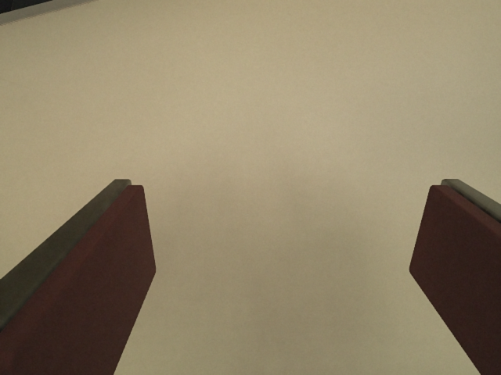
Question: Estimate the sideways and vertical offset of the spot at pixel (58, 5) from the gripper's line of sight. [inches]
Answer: 5.8 in left; 2.5 in up.

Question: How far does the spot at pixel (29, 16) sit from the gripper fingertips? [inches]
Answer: 10.4 in.

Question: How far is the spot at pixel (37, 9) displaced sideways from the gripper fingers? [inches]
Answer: 6.4 in left.

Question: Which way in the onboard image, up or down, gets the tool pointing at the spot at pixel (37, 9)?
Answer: Up.

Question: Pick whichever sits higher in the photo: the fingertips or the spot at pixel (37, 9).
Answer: The spot at pixel (37, 9).

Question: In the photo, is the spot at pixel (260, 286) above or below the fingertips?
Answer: Below.

